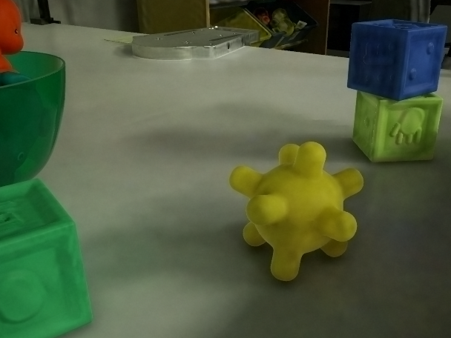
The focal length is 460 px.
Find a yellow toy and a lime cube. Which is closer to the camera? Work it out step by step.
Yellow toy: at (288, 198), depth ≈ 22.6 cm
Lime cube: at (417, 124), depth ≈ 37.3 cm
Compare the depths: 22.6 < 37.3
Closer: yellow toy
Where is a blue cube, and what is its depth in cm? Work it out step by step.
Pixel: (380, 61)
Edge pixels: (349, 54), (441, 65)
Size in the image = √((441 − 349)² + (65 − 54)²) = 93 px
True size ≈ 7.4 cm
Distance = focal length × true size / size in the image = 460 × 7.4 / 93 = 36.6 cm
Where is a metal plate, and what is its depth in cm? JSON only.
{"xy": [227, 38], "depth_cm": 85.0}
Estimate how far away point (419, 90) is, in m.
0.37
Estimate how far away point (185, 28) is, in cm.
140.1
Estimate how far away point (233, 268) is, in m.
0.25
